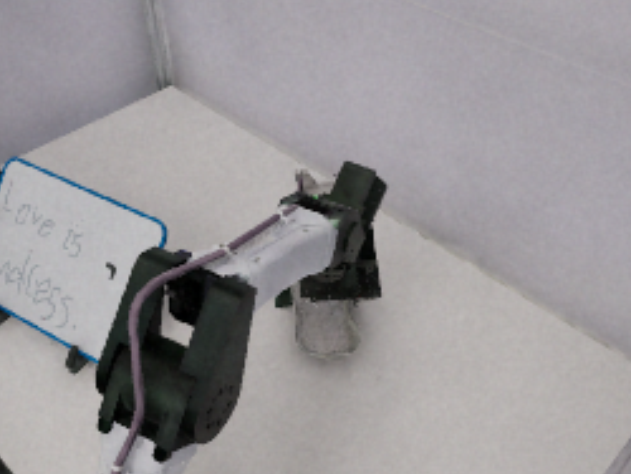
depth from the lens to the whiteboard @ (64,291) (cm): 87.7
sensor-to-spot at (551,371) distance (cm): 87.3
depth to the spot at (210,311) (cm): 44.4
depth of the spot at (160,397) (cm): 44.8
